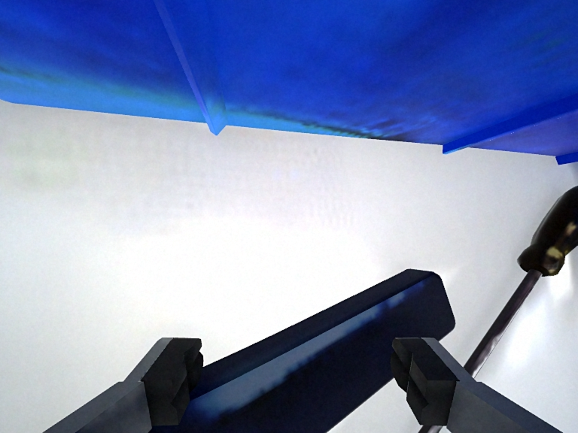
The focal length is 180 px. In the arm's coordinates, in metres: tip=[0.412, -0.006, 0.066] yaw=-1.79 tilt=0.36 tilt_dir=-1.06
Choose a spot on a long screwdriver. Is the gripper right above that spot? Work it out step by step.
Long screwdriver: at (551, 232)
Going straight down, the gripper lands at: (284, 321)
Offset right in the picture: about 0.221 m
Offset up in the picture: about 0.044 m
Picture right, in the arm's axes = (cos(yaw), sin(yaw)) = (cos(-1.79), sin(-1.79)) = (-0.217, -0.976)
Picture up, in the arm's axes = (-sin(yaw), cos(yaw)) = (0.976, -0.217)
Move = offset right * picture right + offset up * picture up = 0.221 * (-0.217, -0.976) + 0.044 * (0.976, -0.217) = (-0.005, -0.225) m
Goal = tip + move = (0.412, -0.006) + (-0.005, -0.225) = (0.407, -0.231) m
Length of the move = sqrt((-0.005)^2 + (-0.225)^2) = 0.225 m
Lined up (within 0.02 m)? 0.225 >= 0.02, so no
